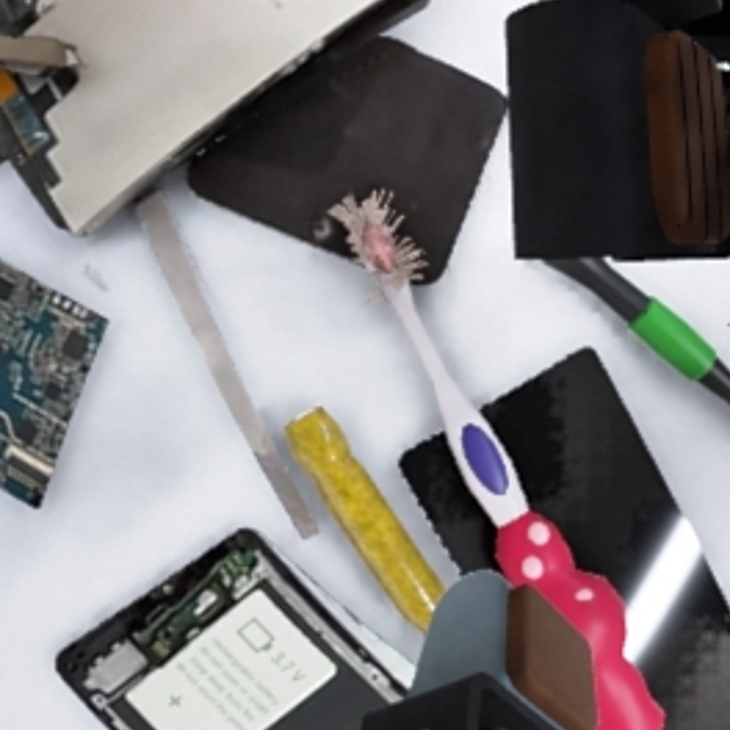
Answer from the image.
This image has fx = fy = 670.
what's the real distance the spot at [247, 700] to the yellow handled screwdriver seen at [363, 529]
In cm, please. Reply in plain English. That's roughly 6.4 centimetres.
Depth reading at the yellow handled screwdriver seen at [363, 529]? In cm, please. Reply in plain English. Somewhere near 17.6 centimetres.
So how far away from us is the pink handled toothbrush seen at [546, 559] in this picture? In cm, please. Reply in plain English. Maybe 17.6 centimetres.
Work out how far the spot at [125, 476] is from the camera's viewpoint. In cm, please. Reply in plain English. Around 18.5 centimetres.
